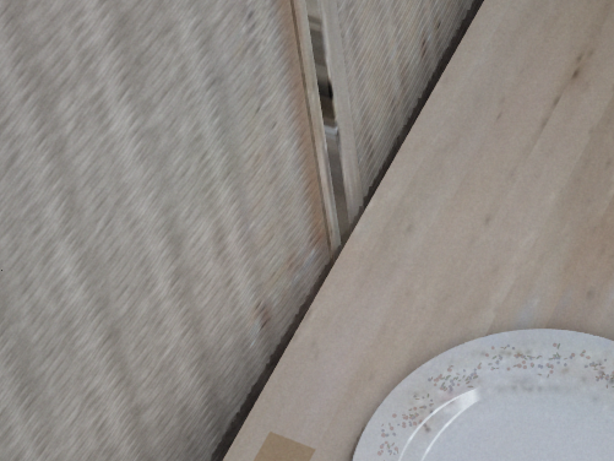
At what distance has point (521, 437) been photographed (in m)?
1.973

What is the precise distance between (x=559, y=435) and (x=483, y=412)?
5.4 cm

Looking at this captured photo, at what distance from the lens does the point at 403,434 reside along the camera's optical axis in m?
1.971

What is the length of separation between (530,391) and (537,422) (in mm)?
23

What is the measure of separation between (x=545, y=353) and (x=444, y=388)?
73 mm

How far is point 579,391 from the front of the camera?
6.506 ft

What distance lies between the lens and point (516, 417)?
1.982m

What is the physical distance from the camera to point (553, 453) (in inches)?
77.33

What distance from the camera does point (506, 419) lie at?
6.500ft

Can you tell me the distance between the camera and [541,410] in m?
1.982

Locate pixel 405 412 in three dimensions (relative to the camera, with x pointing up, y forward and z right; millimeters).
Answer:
(-122, 1978, 66)

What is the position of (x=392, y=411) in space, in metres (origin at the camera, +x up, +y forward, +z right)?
(-0.121, 1.978, 0.057)

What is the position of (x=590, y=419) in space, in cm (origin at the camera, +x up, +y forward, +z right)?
(-12.7, 197.5, 18.9)

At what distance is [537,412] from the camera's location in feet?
6.502

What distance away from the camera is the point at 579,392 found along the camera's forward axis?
1983 mm

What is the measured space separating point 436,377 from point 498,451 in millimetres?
67

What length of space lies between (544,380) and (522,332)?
3.7cm

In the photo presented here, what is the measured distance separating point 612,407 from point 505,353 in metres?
0.081
